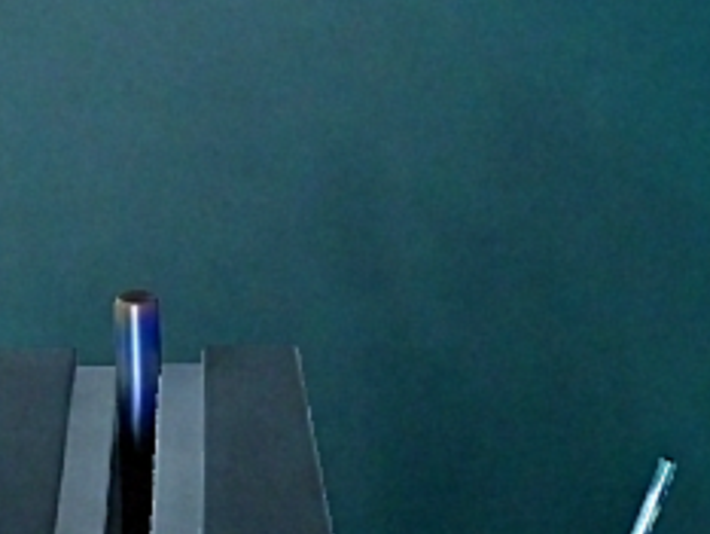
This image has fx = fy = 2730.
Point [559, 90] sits 339 mm from the camera.
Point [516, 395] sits 352 mm from the camera.
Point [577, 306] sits 349 mm from the camera.
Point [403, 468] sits 355 mm from the camera.
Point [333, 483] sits 355 mm from the camera.
